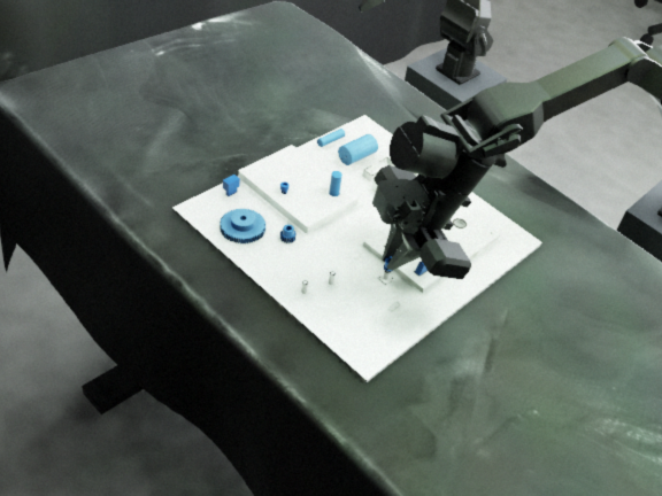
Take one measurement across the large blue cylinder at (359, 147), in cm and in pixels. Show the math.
True size: about 6.6 cm
Endpoints: (339, 158), (376, 140)
Apparent size = sqrt((376 - 339)^2 + (158 - 140)^2) = 41 px
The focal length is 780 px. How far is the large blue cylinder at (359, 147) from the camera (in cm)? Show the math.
Distance = focal length * true size / apparent size = 780 * 6.6 / 41 = 125.6 cm
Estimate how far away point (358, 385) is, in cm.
95.8
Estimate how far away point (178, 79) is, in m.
1.310
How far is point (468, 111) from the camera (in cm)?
94.8
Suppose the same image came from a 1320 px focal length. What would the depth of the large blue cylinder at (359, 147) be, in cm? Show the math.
Distance = focal length * true size / apparent size = 1320 * 6.6 / 41 = 212.5 cm
